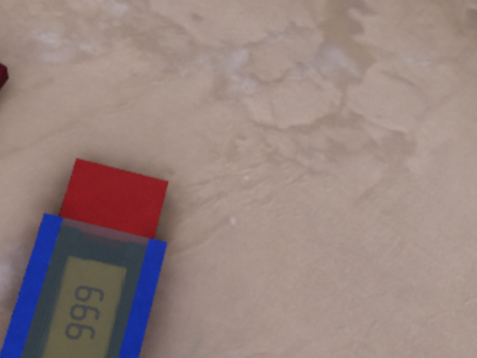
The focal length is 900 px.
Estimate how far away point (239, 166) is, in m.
0.38
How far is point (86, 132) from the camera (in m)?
0.37
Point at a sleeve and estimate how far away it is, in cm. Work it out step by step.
Location: (84, 328)
Opposite edges: (11, 315), (140, 347)
Size in pixels = sqrt((140 - 11)^2 + (347 - 315)^2) = 133 px
Physical size ≈ 4.6 cm
Depth = focal length * physical size / size in pixels = 900 * 4.6 / 133 = 31.1 cm
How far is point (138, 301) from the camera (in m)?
0.33
